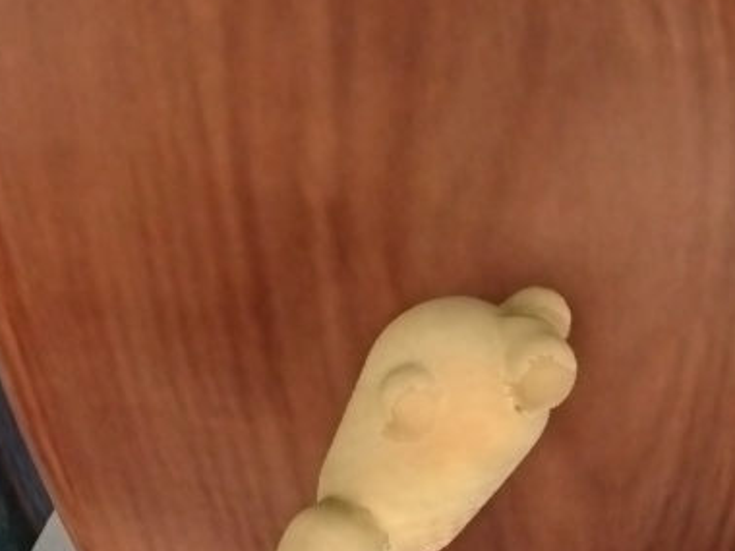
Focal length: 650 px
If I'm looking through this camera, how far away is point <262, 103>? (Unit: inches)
~3.8 inches
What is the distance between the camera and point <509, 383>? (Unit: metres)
~0.064 metres
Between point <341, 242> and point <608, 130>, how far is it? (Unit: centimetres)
~4.7 centimetres
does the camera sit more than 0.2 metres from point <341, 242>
no
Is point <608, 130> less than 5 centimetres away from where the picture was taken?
no
